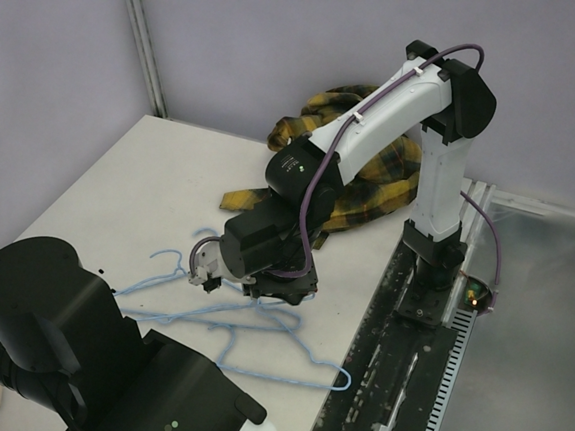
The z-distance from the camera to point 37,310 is 328 mm.
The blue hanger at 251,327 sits 1084 mm from the camera.
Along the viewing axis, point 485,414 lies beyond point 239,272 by 203 mm.
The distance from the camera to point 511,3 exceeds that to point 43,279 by 723 mm.
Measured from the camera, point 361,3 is 1182 mm away.
